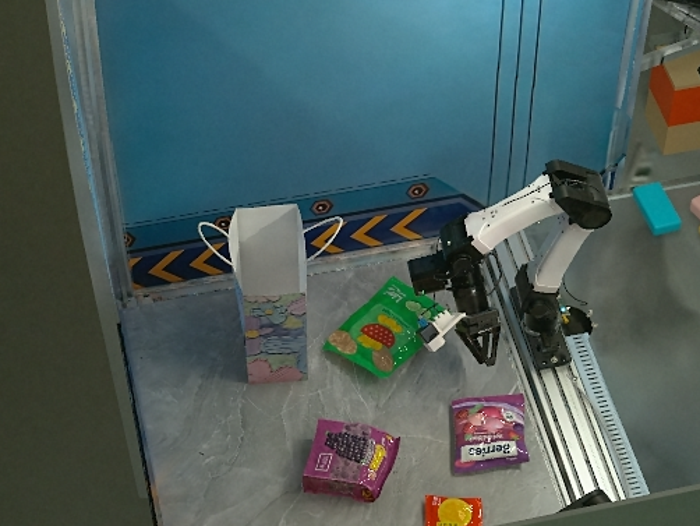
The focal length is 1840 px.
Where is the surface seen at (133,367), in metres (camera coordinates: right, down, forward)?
(-0.414, 0.200, 3.535)

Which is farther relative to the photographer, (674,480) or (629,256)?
(629,256)

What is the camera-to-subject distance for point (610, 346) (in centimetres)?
355.8

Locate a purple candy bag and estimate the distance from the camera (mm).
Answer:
[497,433], 3384 mm

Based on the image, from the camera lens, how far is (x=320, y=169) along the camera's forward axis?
3.563 meters

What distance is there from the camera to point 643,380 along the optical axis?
3.507 metres

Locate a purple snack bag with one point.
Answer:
(332,456)

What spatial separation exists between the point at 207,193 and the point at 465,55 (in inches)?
22.24

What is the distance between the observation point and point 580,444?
11.242ft

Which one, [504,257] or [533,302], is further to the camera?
[504,257]

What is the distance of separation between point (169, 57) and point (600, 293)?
0.996 m

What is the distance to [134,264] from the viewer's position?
3.656 metres

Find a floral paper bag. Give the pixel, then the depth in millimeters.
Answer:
(274, 275), 3588 millimeters

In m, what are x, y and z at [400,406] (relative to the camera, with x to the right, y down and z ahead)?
(0.096, 0.269, 3.467)

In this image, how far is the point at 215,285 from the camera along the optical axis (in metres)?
3.718

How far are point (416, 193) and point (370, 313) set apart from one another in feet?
0.908

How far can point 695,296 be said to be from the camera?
3.635 meters

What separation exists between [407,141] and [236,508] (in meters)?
0.780

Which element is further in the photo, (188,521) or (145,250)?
(145,250)

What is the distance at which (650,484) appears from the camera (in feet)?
11.017

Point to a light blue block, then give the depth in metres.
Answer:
[647, 197], 3.765 metres
